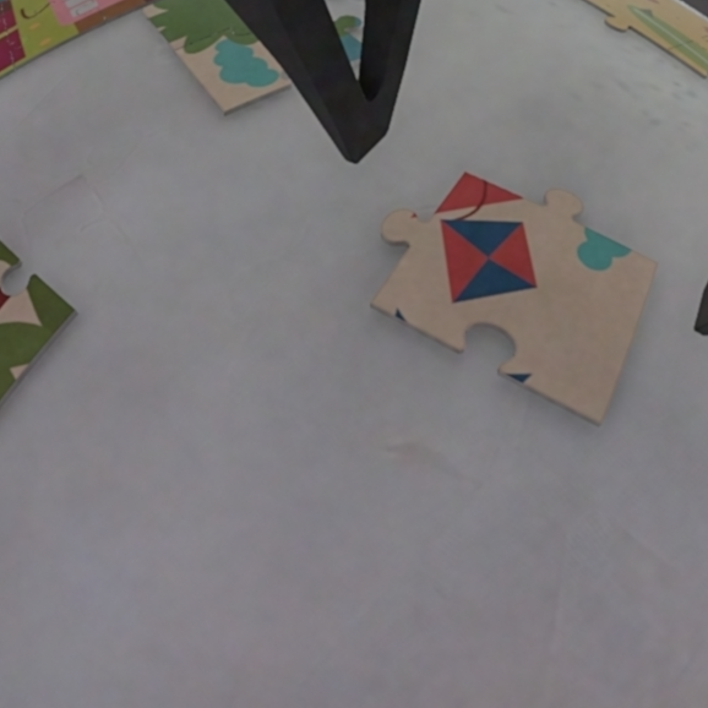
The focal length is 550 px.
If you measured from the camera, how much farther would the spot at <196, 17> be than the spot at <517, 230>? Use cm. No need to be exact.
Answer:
around 6 cm
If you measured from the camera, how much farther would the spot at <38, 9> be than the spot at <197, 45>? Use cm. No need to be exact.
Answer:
around 4 cm
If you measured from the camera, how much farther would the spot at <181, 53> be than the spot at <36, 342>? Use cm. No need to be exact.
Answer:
around 5 cm
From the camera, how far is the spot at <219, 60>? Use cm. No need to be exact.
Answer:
around 17 cm
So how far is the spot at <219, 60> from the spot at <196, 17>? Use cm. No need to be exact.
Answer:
around 4 cm
